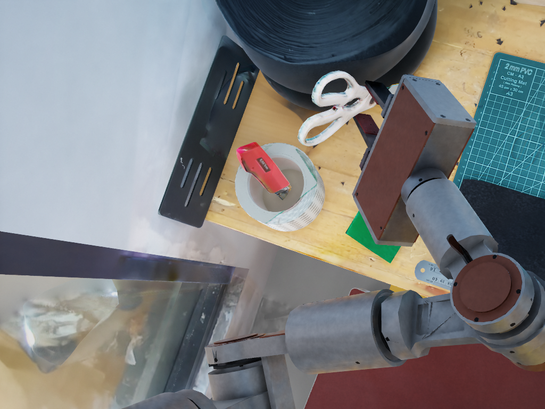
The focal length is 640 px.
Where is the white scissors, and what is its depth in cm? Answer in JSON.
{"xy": [346, 111], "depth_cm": 72.1}
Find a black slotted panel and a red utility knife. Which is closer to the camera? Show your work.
Black slotted panel: at (206, 120), depth: about 90.8 cm
Red utility knife: at (247, 155), depth: about 79.5 cm
Compare the depths: 79.5 < 90.8
Closer to the camera: red utility knife
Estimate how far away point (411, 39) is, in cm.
77.8
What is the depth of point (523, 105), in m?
0.892
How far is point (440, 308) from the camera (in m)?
0.576
